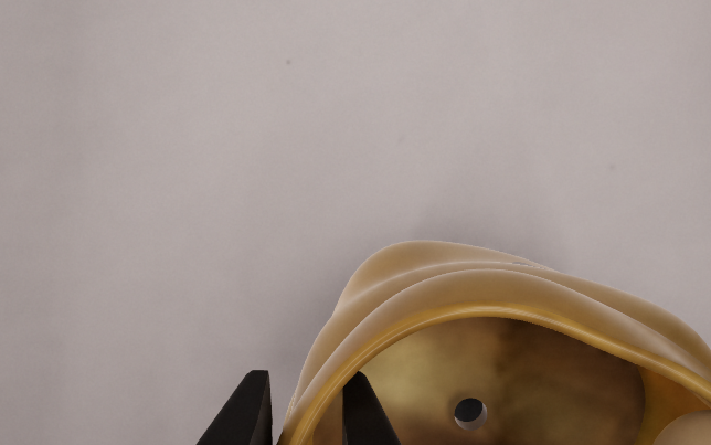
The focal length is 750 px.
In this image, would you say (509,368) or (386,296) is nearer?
(386,296)

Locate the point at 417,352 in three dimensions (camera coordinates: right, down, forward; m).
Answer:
(0.014, 0.029, 0.168)

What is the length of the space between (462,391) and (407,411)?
13 mm

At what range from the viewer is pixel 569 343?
169mm

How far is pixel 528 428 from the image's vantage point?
0.170 meters

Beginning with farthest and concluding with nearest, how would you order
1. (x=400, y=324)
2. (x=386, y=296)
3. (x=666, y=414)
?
(x=666, y=414) > (x=386, y=296) > (x=400, y=324)

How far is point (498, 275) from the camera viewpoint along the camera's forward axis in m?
0.105

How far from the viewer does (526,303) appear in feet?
0.323

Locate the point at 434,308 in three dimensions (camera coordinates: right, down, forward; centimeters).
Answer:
(1.0, 1.1, 9.7)

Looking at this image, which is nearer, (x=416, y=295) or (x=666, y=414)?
(x=416, y=295)

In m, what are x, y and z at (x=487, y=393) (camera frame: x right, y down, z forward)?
(0.030, 0.038, 0.169)

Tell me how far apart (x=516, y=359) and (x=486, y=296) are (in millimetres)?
76

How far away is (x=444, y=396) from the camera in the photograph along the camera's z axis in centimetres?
16.9

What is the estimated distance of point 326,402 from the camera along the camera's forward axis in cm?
9.6

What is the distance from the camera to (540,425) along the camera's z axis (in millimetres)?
170

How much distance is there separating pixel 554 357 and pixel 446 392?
0.083 feet

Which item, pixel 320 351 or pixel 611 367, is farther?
pixel 611 367

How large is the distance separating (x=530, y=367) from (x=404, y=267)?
1.90 inches

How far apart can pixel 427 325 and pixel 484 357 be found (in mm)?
77

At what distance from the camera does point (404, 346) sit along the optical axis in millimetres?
168

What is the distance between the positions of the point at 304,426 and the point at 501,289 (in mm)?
31

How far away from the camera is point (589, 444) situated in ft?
0.558

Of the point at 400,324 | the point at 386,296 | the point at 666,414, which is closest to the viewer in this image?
the point at 400,324
